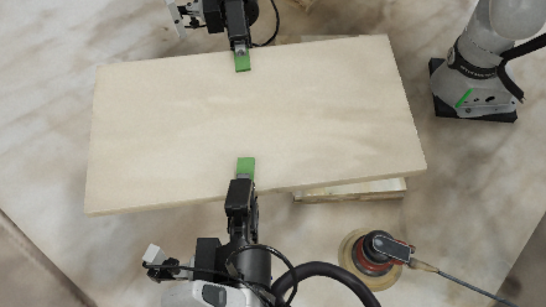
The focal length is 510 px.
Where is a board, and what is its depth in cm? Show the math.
Pixel: (336, 138)
Opposite edges: (89, 142), (407, 101)
Span in pixels = sqrt((407 - 89)^2 + (142 - 101)^2) = 321 px
Physical span: about 45.0 cm
Depth = focal length * physical span / span in pixels = 510 * 45.0 / 321 = 71.5 cm
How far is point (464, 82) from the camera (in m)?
1.19
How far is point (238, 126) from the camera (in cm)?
71.5
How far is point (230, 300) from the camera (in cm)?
55.4
